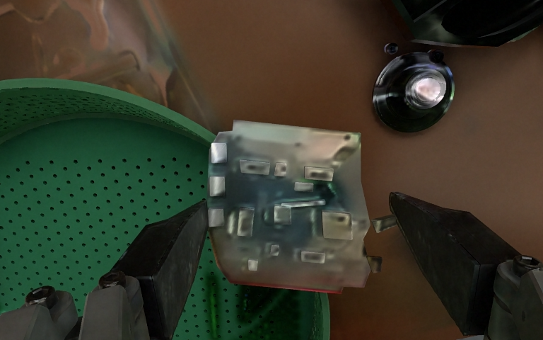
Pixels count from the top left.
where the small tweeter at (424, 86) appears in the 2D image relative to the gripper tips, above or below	above
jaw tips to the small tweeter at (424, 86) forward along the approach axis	0.05 metres
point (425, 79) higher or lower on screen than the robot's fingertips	higher
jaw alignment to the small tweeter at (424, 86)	0.07 metres right, 0.04 metres up
